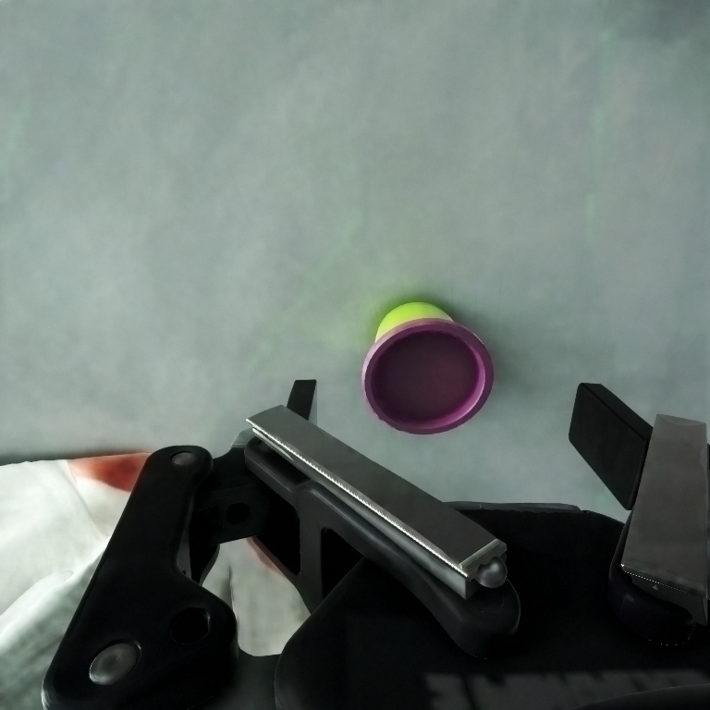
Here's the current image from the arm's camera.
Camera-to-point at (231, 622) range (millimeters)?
68 mm
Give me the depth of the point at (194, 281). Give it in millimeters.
225 mm
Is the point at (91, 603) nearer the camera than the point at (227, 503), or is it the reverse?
The point at (91, 603)
